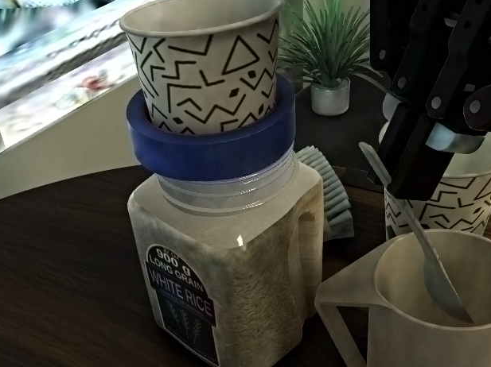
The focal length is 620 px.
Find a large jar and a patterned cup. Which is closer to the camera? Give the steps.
Large jar: at (206, 262), depth ≈ 35.2 cm
Patterned cup: at (194, 40), depth ≈ 29.6 cm
Compare the depths: 29.6 < 35.2
Closer to the camera: patterned cup
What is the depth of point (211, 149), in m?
0.322
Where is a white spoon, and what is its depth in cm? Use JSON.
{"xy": [433, 283], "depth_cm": 32.8}
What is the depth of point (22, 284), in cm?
52.1
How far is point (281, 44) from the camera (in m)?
1.557
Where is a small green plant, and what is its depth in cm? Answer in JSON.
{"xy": [336, 54], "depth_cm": 144.9}
